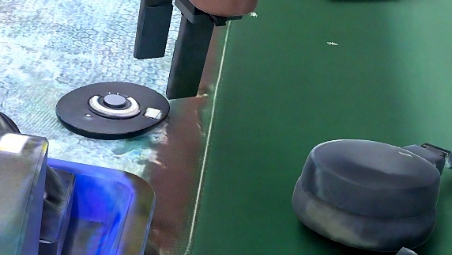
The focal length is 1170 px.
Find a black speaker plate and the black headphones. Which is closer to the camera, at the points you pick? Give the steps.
Black speaker plate: at (116, 116), depth ≈ 89.1 cm
Black headphones: at (397, 194), depth ≈ 74.3 cm
Depths: 74.3 < 89.1
Closer to the camera: black headphones
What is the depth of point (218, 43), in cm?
106.3
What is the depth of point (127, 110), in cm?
89.9
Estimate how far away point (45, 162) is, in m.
0.64
